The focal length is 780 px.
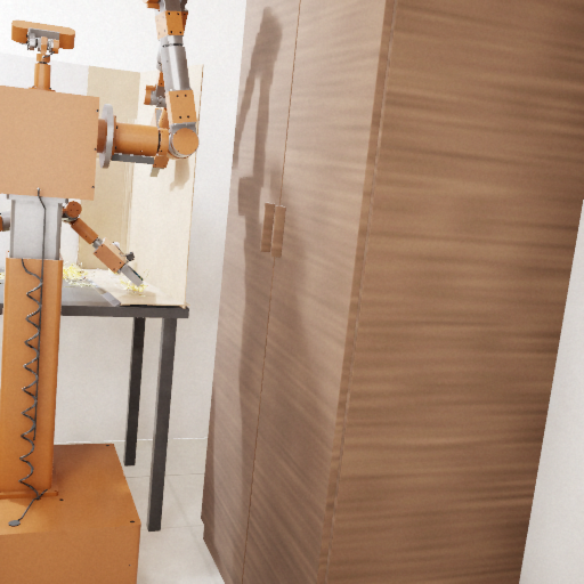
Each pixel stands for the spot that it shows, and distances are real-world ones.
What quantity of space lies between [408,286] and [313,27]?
627 millimetres

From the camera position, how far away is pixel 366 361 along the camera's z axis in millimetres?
1497

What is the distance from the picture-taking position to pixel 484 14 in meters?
1.44

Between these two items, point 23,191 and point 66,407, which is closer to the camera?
point 23,191

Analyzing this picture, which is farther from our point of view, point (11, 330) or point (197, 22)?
point (197, 22)

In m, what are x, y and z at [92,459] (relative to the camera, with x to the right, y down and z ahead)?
(-0.604, 0.507, 2.358)

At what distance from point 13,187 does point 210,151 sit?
4.217 feet

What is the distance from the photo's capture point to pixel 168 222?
248.3cm

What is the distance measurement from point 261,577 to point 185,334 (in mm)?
1474

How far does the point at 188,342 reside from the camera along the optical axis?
3.23m

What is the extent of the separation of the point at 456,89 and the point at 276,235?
562 mm

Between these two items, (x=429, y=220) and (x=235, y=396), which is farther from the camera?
(x=235, y=396)

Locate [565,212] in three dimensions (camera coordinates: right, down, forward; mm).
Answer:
(559, -162, 1588)

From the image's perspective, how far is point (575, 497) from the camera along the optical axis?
1590 millimetres

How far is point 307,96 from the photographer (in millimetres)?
1713

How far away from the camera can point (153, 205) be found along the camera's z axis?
8.595ft

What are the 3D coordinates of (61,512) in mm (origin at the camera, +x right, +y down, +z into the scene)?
(-596, 570, 2005)

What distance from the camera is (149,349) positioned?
3176 millimetres

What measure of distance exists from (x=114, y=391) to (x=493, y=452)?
1.90 metres

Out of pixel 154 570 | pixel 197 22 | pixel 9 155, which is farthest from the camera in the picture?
pixel 197 22

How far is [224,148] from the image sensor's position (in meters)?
3.12

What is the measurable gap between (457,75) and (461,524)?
3.028 ft

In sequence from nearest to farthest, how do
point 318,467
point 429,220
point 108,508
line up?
point 429,220 → point 318,467 → point 108,508
